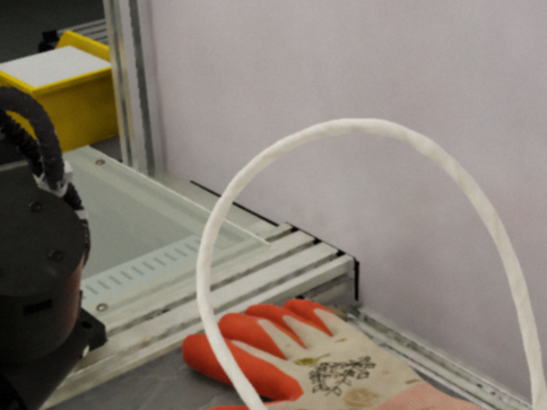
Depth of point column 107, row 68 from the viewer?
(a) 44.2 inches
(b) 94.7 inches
(a)
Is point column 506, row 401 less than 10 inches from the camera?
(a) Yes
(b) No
(b)
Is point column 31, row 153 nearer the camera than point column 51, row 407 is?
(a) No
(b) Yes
(b)
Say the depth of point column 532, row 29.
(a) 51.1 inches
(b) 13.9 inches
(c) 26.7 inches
(c)
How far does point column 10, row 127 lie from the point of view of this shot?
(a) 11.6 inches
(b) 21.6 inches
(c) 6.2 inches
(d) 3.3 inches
(b)
